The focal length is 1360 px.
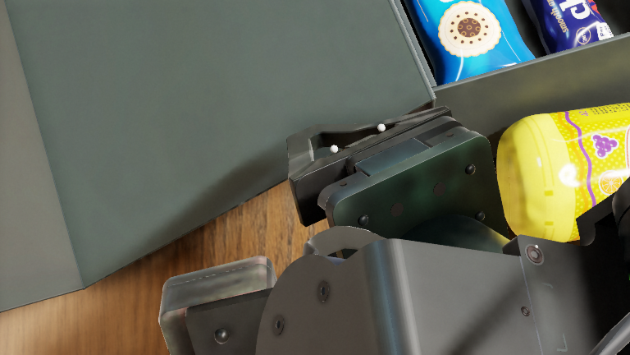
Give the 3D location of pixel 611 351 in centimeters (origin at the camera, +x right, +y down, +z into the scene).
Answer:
(6.4, 3.7, 29.2)

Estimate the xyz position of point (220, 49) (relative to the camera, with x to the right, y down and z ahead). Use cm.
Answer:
(-4.3, -5.8, 62.4)

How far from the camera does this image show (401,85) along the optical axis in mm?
578

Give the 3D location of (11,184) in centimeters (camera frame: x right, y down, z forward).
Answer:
(-14.2, 0.3, 64.0)

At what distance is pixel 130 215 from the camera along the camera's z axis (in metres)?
0.62

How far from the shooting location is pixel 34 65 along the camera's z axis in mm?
668

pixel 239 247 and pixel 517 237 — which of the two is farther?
pixel 239 247

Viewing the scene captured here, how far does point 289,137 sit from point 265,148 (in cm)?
3.5

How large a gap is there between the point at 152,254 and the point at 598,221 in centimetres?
27.1

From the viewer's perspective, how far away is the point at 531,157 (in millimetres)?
587

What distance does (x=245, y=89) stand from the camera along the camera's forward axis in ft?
2.00

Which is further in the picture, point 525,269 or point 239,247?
point 239,247

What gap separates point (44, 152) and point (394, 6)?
0.18 meters

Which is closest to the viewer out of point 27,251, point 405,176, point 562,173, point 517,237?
point 517,237

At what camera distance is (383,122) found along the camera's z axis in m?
0.53

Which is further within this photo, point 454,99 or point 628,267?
point 454,99

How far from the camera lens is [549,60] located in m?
0.58

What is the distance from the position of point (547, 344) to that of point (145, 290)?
0.28m

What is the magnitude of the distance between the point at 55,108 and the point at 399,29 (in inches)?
6.98

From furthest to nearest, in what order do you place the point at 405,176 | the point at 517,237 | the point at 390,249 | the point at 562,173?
the point at 562,173 → the point at 405,176 → the point at 517,237 → the point at 390,249

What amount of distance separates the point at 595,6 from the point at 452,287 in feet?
1.10

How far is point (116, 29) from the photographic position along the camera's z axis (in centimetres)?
65.3

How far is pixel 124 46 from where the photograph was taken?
64.8cm
